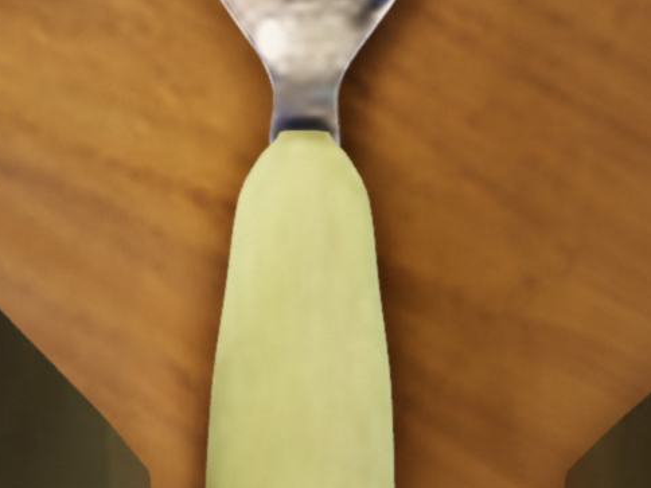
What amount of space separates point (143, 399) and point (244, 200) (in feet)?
0.09

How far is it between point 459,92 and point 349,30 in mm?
16

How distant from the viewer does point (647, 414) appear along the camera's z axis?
0.200ft

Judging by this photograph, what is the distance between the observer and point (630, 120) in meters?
0.10

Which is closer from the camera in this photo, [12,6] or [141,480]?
[141,480]

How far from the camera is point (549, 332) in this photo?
0.10 metres

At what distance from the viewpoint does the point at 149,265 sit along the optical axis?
0.317ft

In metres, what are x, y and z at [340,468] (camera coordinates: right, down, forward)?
(0.002, 0.023, 0.079)

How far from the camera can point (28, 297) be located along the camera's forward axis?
97mm

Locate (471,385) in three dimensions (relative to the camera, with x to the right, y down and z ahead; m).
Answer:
(0.018, 0.017, 0.094)

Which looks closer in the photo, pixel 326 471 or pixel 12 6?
pixel 326 471

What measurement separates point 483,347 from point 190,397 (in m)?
0.04

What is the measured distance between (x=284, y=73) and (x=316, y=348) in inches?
1.32

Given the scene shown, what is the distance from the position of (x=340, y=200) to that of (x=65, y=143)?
3.8 centimetres

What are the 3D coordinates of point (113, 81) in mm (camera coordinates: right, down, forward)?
(-27, -21, 98)

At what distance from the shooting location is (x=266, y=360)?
81mm

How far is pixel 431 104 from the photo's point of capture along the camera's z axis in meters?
0.10

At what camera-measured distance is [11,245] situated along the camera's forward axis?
0.319ft

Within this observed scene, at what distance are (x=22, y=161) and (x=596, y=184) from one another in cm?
7.3

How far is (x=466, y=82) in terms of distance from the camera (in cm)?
9.7

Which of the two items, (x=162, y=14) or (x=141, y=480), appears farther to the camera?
(x=162, y=14)
